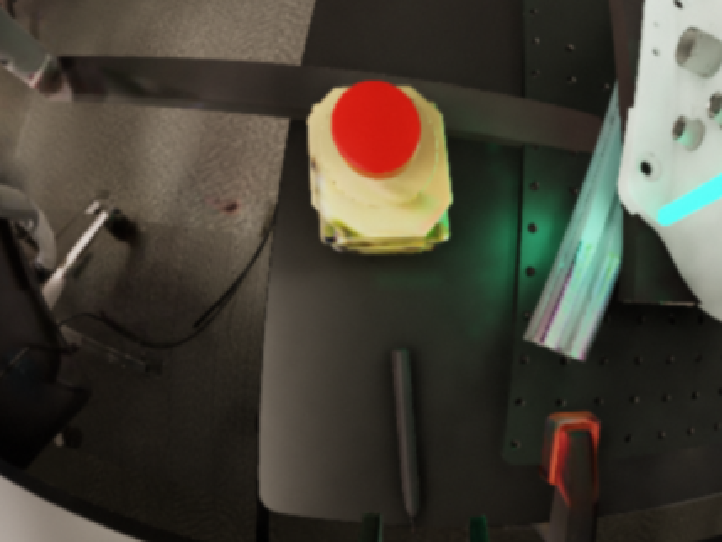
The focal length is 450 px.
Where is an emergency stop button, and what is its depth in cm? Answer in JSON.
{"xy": [350, 135], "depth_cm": 17.2}
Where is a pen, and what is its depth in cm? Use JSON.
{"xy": [406, 448], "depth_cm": 22.7}
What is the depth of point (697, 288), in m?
0.209
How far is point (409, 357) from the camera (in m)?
0.246
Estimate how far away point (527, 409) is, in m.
0.237
